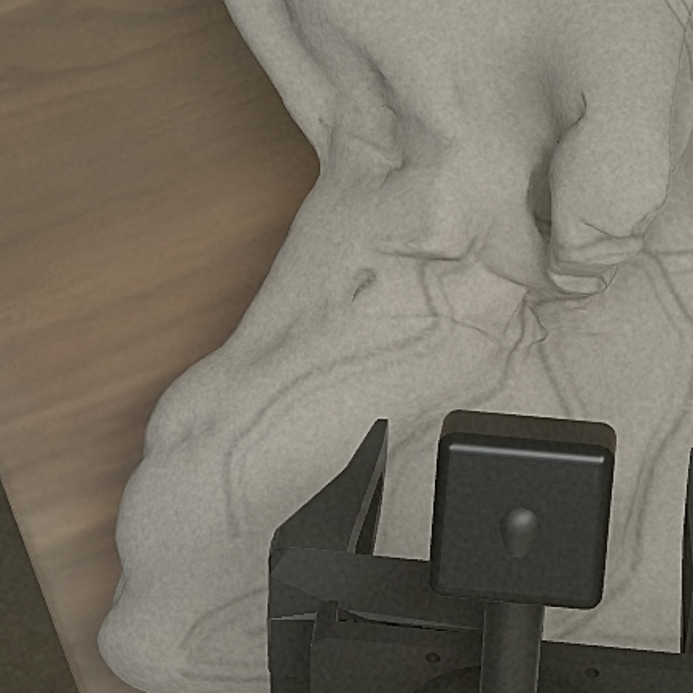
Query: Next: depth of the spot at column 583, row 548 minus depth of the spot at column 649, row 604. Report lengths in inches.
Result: -9.9 in.
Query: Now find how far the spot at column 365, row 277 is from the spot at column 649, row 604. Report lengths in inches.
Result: 5.2 in.
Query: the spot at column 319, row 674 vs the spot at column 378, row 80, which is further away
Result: The spot at column 378, row 80.
